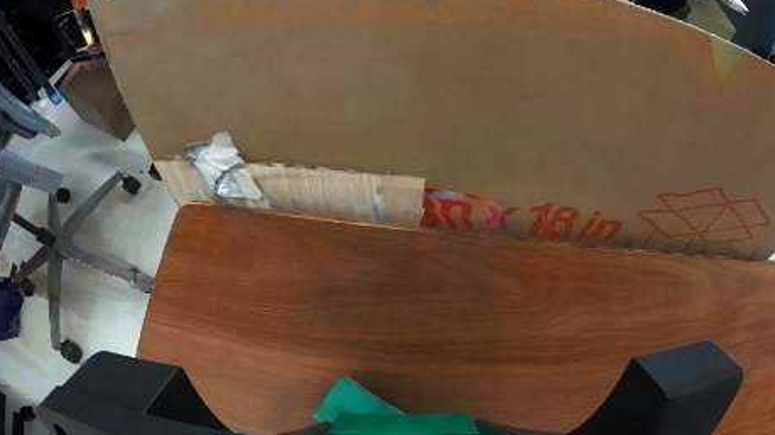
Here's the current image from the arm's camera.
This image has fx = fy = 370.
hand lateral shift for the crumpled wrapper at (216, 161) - left: 13 centimetres
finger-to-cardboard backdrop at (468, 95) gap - 17 centimetres
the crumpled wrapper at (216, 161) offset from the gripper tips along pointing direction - 14 centimetres
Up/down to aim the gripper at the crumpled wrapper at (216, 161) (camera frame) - up
